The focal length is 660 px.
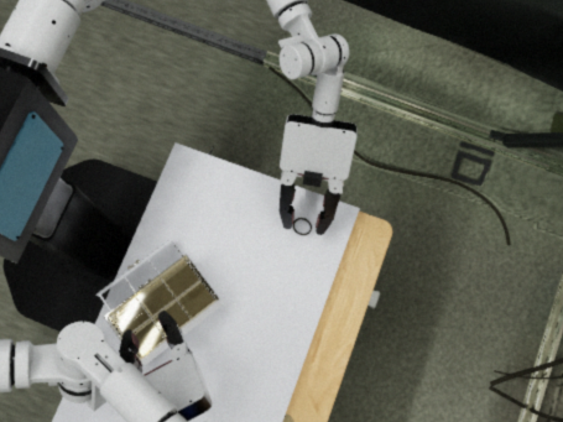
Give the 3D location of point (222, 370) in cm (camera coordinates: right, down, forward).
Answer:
(-13.9, 37.3, 153.8)

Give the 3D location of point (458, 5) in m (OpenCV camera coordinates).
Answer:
(0.581, -0.677, 2.190)

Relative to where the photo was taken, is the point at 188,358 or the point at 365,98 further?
the point at 365,98

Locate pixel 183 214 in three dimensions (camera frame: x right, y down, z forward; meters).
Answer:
(-0.245, 0.009, 1.635)

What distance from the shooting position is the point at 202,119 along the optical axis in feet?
7.613

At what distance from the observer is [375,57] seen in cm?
237.7

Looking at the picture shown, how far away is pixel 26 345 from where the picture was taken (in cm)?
116.2

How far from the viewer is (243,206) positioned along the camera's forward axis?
5.381 feet

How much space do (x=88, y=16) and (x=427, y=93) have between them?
50.61 inches

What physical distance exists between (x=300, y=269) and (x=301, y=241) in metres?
0.067

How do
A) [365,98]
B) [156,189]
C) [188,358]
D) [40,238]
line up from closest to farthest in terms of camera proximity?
1. [188,358]
2. [40,238]
3. [156,189]
4. [365,98]

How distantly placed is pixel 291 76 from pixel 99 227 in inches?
27.85

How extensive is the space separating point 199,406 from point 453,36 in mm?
1684

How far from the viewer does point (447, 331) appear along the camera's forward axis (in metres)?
2.128

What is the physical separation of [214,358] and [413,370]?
2.653 ft

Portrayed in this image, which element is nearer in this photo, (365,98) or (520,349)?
(520,349)

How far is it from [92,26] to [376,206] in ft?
4.091

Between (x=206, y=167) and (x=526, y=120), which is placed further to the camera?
(x=526, y=120)

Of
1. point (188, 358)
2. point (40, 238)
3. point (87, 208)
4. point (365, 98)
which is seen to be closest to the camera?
point (188, 358)

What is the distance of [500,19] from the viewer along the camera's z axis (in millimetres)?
2153

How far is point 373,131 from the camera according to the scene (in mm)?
2304

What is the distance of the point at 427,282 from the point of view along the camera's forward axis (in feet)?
7.113

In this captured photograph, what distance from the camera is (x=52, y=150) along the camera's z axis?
4.053 ft
